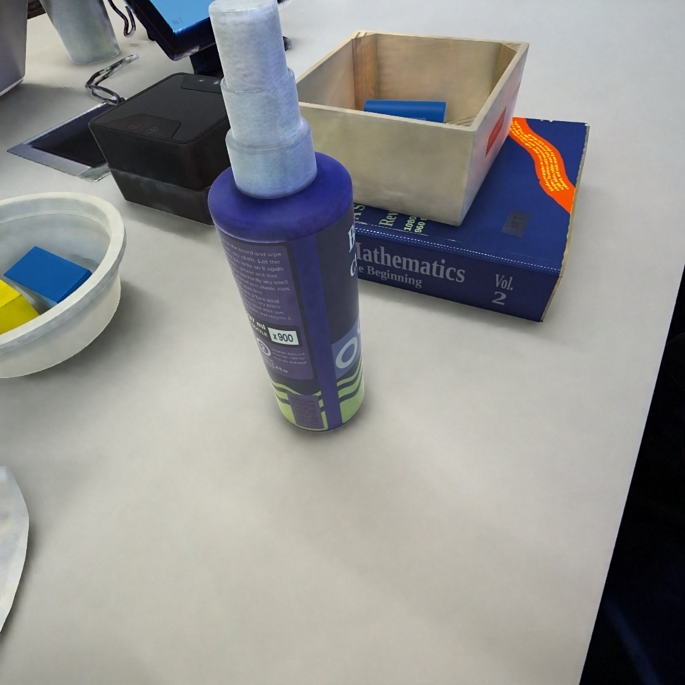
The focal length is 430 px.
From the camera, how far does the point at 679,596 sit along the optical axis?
2.635 ft

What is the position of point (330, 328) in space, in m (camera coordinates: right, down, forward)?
(-0.005, -0.006, 0.175)

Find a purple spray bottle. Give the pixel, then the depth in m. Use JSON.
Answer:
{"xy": [312, 306], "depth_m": 0.161}

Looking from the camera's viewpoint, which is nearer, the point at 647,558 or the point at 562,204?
the point at 562,204

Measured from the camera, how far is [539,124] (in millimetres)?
346

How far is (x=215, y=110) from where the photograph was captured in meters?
0.35

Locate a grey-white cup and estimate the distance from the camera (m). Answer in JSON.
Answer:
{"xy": [83, 18], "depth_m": 0.628}

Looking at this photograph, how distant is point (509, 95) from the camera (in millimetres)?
286

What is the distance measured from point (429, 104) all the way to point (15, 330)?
0.30 metres

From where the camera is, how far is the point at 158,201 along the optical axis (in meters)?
0.38

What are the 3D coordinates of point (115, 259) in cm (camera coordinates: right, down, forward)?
(-13.5, -4.9, 25.4)

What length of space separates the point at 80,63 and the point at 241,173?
0.76 m

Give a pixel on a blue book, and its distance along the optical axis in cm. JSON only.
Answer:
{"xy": [538, 201], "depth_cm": 28.5}

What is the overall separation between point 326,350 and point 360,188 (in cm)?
14.9

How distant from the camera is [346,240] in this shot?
15.2 cm

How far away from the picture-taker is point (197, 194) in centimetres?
34.5

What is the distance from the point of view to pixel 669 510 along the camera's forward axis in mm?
899

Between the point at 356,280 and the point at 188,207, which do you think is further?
the point at 188,207

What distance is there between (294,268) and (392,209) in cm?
16.3

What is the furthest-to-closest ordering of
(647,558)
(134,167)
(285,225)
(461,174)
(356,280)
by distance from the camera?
(647,558), (134,167), (461,174), (356,280), (285,225)
